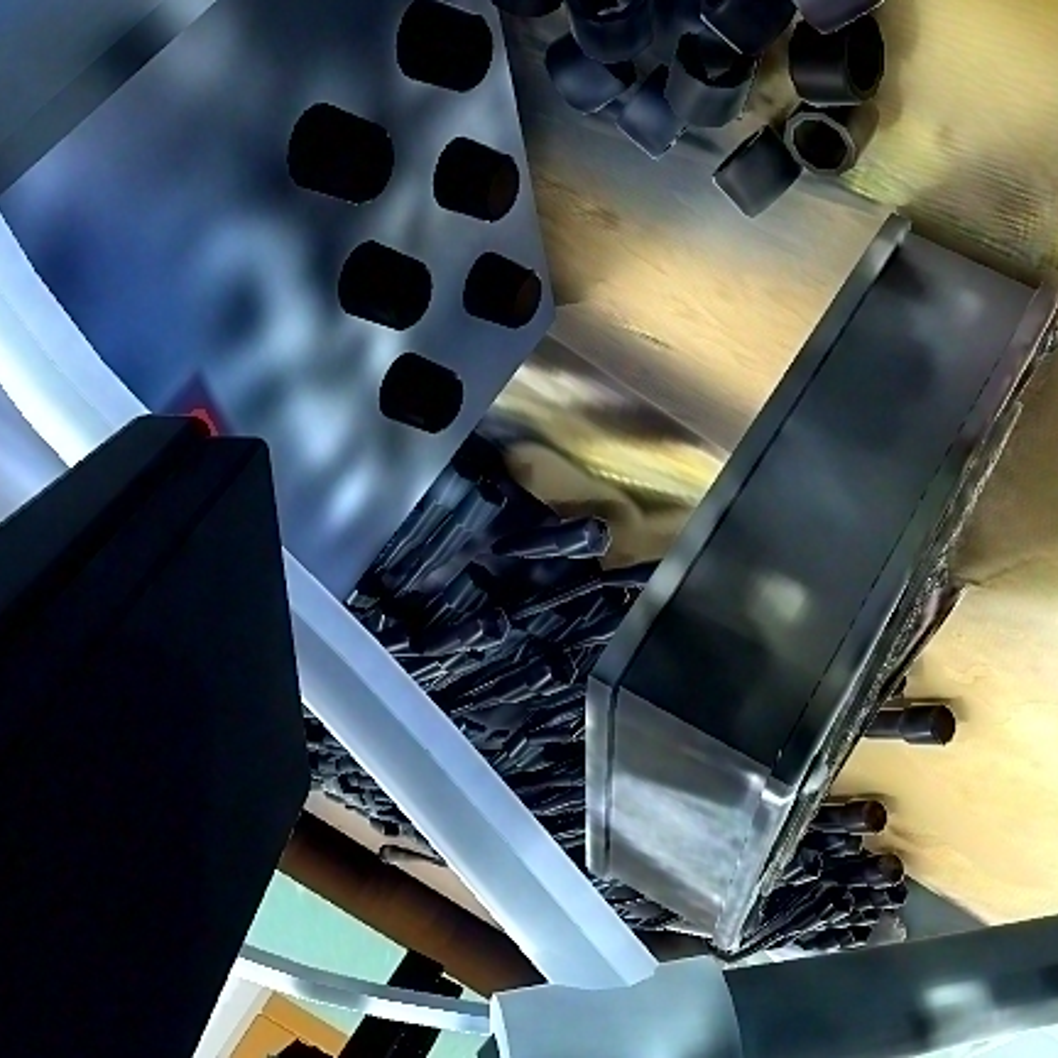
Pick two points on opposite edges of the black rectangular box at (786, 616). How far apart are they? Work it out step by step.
Real size ≈ 14.9 cm
Endpoints: (622, 883), (999, 274)
Apparent size = √((999 − 622)² + (883 − 274)²) = 716 px
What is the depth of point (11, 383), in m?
0.155
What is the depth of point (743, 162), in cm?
25.5
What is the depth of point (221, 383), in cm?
23.6
